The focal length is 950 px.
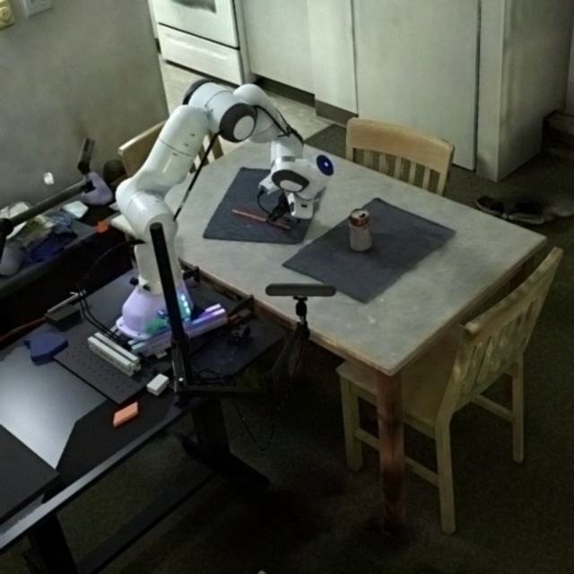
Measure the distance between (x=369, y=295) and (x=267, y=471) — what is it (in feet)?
2.767

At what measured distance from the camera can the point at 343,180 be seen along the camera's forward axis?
3.251m

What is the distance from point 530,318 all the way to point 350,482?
843 millimetres

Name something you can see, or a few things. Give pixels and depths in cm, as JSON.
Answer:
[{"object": "shoe", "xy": [534, 213], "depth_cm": 419.8}, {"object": "blue mat", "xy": [395, 250], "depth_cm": 289.7}, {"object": "chair", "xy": [440, 380], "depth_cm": 286.7}]

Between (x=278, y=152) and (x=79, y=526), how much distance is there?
1390 mm

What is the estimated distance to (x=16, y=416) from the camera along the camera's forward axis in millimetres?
2512

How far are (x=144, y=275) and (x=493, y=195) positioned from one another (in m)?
2.338

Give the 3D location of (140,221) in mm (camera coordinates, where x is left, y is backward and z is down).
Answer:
(373, -2424, -165)

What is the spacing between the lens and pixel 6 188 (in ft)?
12.624

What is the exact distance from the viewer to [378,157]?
4833mm

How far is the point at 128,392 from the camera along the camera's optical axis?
252.6 cm

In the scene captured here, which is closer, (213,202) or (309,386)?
(213,202)

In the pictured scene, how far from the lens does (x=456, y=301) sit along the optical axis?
2.680m

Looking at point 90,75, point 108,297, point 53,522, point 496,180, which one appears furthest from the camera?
point 496,180

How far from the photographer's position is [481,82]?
431.1cm

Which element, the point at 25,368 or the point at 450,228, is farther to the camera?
the point at 450,228

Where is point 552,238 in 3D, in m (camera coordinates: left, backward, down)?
(-1.155, -4.144, -0.212)

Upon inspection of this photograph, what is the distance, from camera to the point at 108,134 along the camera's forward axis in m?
4.106
